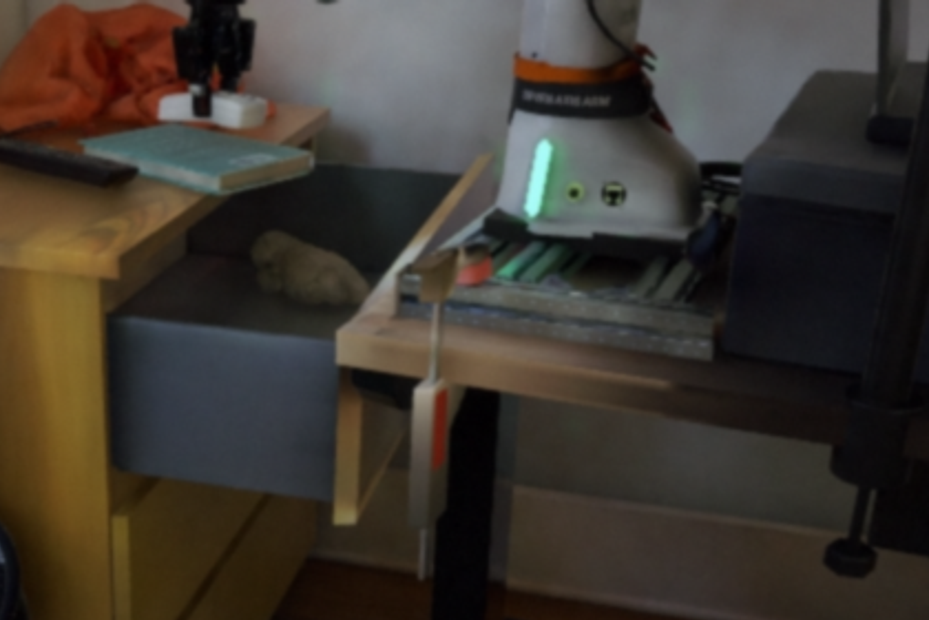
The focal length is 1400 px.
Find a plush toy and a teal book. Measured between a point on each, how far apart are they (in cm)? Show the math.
Plush toy: at (308, 282), depth ~ 189.7 cm
Teal book: at (144, 151), depth ~ 162.9 cm
Gap in the image plane ~ 22.8 cm
Depth gap = 189.7 - 162.9 = 26.8 cm
Total distance = sqrt(gap in the image plane**2 + depth gap**2) = sqrt(22.8**2 + 26.8**2) = 35.2 cm
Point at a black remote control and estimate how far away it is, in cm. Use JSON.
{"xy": [105, 169], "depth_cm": 153.7}
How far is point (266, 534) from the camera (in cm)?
200.9
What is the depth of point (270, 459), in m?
1.399
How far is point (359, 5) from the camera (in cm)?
202.7
